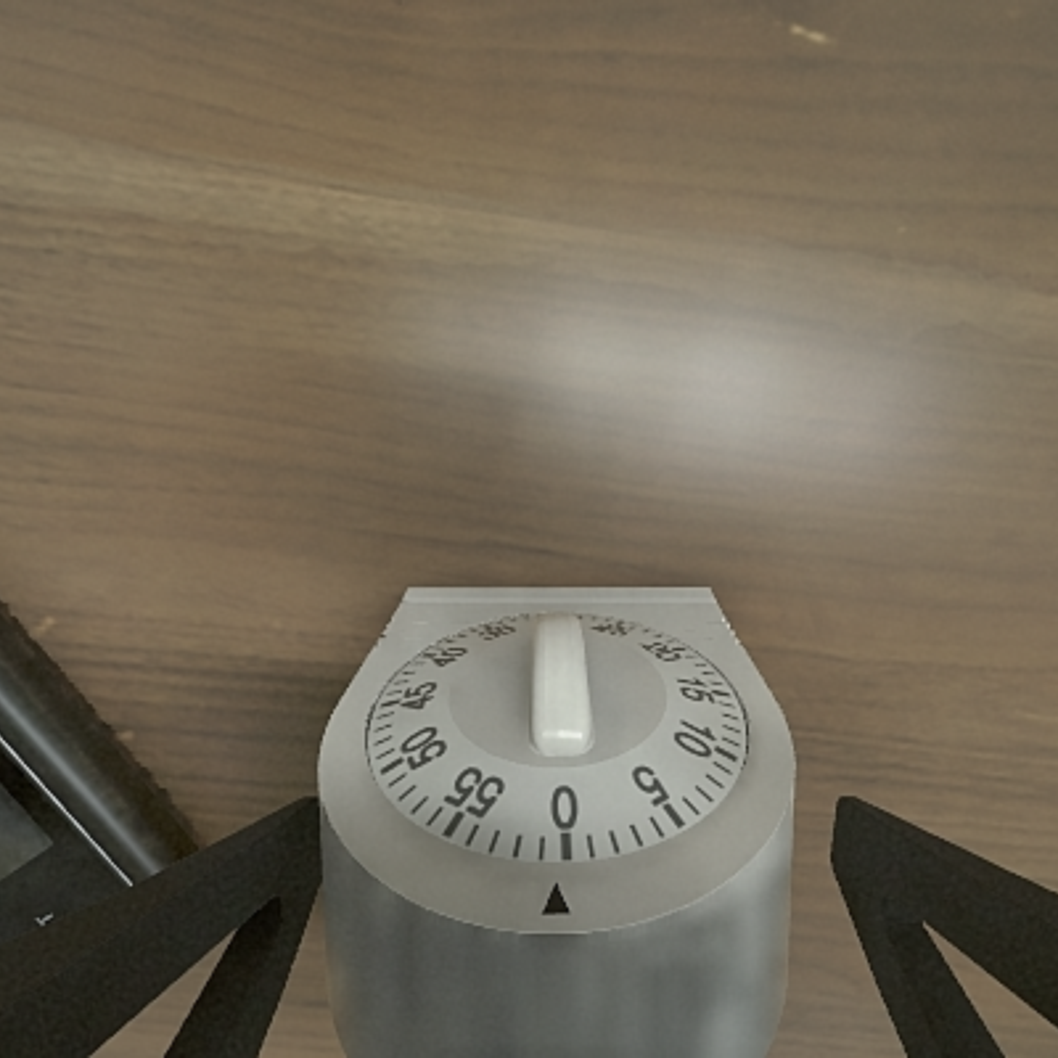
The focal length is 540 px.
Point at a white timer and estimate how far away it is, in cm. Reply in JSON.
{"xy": [525, 800], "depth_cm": 7.1}
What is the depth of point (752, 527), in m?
0.138
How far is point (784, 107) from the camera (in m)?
0.123
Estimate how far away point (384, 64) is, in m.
0.121
